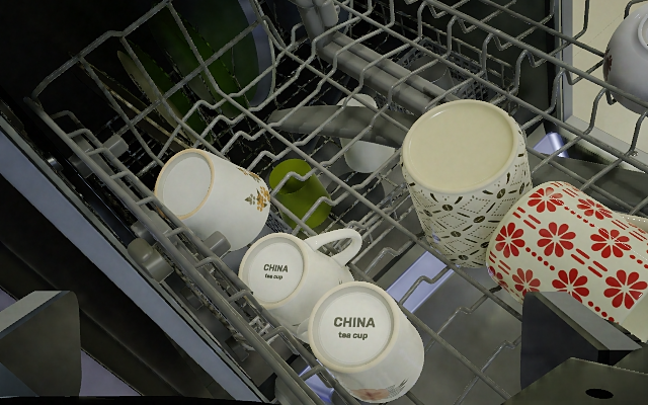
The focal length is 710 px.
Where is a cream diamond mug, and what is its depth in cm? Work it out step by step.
Location: (469, 176)
Edge pixels: (414, 203), (528, 162)
Size in the image = sqrt((528 - 414)**2 + (203 - 162)**2) = 121 px
Physical size ~ 7.6 cm
Distance = focal length * physical size / size in the image = 710 * 7.6 / 121 = 44.6 cm
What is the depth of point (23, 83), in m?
0.99
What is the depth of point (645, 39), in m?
0.51
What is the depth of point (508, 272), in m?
0.44
